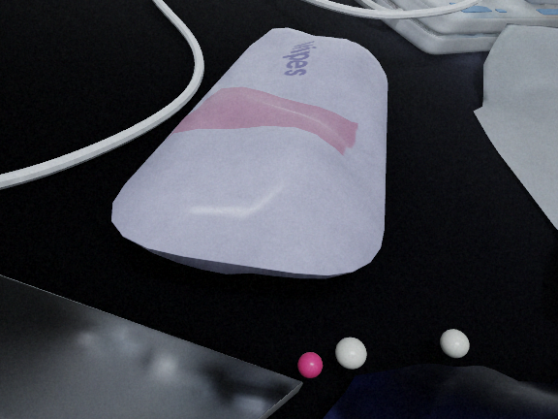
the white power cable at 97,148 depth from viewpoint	17.6 centimeters
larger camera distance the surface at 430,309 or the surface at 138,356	the surface at 430,309
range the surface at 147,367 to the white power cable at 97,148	8.3 centimeters
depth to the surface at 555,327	17.9 centimeters
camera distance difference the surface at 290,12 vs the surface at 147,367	19.6 centimeters
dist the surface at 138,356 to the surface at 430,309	9.3 centimeters
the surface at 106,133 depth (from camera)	19.0 centimeters
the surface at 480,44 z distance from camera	35.0 centimeters
